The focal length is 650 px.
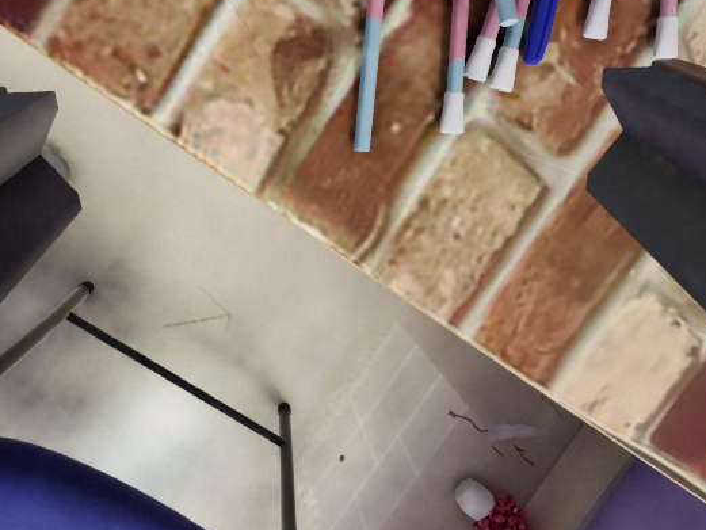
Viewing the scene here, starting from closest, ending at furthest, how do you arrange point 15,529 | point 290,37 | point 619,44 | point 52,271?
1. point 290,37
2. point 619,44
3. point 15,529
4. point 52,271

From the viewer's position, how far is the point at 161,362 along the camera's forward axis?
3.528ft

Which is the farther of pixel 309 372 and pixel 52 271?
pixel 309 372

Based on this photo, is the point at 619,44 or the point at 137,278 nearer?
the point at 619,44

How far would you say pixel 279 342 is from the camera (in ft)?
3.608

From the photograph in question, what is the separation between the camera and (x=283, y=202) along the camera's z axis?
295 mm

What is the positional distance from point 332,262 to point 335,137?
2.618 feet

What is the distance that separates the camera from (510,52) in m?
0.290

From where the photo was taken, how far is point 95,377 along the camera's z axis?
1063 millimetres

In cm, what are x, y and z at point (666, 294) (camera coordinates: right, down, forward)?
(15.8, 1.5, 33.3)

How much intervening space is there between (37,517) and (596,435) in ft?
3.049

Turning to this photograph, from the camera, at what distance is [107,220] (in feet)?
3.354

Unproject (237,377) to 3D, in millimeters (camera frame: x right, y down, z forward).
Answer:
(-196, 191, 1100)

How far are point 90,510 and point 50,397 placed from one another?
52.2cm

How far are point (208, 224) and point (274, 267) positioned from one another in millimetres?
129

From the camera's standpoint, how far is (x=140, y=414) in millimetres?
1085

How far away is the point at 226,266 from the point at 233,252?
2.5cm

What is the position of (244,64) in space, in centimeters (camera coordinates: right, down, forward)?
(-4.7, -8.8, 28.2)

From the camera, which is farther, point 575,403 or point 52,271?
point 52,271

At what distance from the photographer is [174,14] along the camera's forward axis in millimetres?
274

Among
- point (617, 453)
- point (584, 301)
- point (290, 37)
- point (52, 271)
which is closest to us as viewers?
point (290, 37)

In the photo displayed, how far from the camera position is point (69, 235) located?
3.338 feet

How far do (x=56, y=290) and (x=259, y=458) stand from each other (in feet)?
1.452
